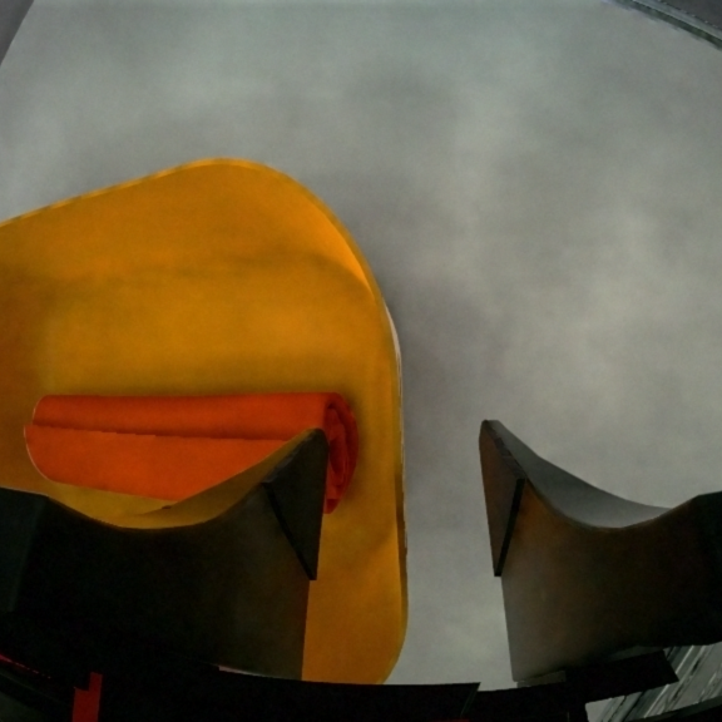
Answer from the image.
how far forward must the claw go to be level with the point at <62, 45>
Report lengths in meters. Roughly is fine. about 0.31 m
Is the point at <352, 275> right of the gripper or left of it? left
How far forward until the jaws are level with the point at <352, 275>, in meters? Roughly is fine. about 0.10 m
